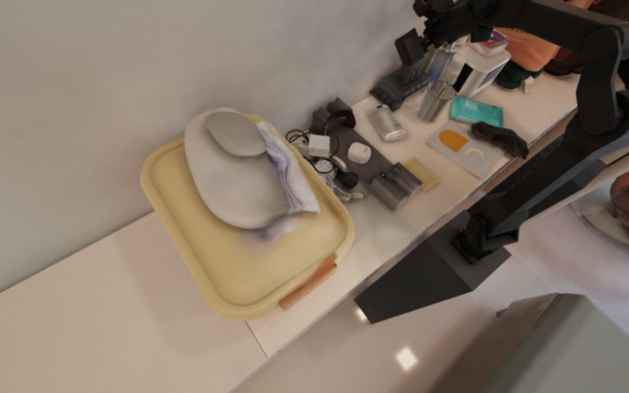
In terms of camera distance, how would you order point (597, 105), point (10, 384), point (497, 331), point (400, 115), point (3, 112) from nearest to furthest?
point (597, 105), point (3, 112), point (10, 384), point (400, 115), point (497, 331)

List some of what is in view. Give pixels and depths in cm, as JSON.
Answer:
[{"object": "clear glass cup", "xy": [426, 109], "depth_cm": 78.1}, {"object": "small white case", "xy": [358, 152], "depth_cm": 72.0}, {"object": "black cloth", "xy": [502, 137], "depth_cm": 77.0}]

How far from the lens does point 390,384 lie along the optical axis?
125.7 centimetres

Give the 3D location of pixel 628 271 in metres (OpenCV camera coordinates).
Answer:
(1.772, 0.425, 1.592)

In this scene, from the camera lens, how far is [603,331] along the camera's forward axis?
0.960 m

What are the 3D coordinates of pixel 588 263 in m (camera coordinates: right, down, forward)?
(1.557, 0.382, 1.600)

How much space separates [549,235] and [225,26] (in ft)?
6.646

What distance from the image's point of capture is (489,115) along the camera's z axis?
832mm

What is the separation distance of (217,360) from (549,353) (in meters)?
1.064

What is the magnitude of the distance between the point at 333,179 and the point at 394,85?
34.6 cm

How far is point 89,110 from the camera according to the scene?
16.02 inches

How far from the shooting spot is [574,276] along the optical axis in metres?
1.557

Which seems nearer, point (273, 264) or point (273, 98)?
point (273, 264)

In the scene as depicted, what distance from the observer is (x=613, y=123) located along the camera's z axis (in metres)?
0.313

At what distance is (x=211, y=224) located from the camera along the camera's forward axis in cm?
40.3

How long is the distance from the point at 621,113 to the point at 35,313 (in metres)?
0.935

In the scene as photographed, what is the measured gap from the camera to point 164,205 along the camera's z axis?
1.402ft

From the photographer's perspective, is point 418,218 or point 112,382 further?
point 418,218
